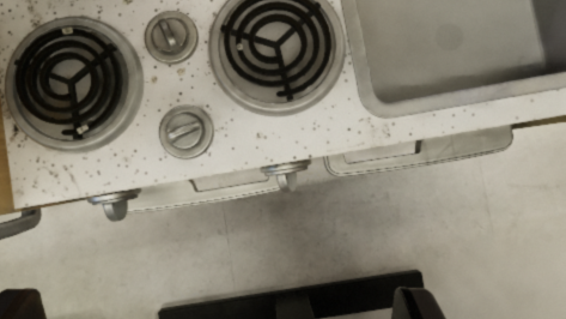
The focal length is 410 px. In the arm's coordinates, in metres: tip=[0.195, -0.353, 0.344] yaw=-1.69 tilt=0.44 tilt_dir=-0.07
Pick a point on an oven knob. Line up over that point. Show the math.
Oven knob: at (285, 180)
Going straight down, the gripper lands at: (259, 187)
Error right in the picture ≈ 0.029 m
Error up in the picture ≈ 0.013 m
Picture right, in the arm's axes = (cos(yaw), sin(yaw)) = (cos(-1.69), sin(-1.69)) = (-0.119, -0.993)
Picture up, in the arm's axes = (-sin(yaw), cos(yaw)) = (0.993, -0.119)
Move = error right × picture right + error up × picture up = 0.029 × (-0.119, -0.993) + 0.013 × (0.993, -0.119) = (0.009, -0.030) m
Target = tip + move = (0.195, -0.353) + (0.009, -0.030) = (0.204, -0.383) m
Distance to move = √(0.009² + (-0.030)²) = 0.031 m
Lined up already (within 0.02 m)? 0.031 ≥ 0.02, so no
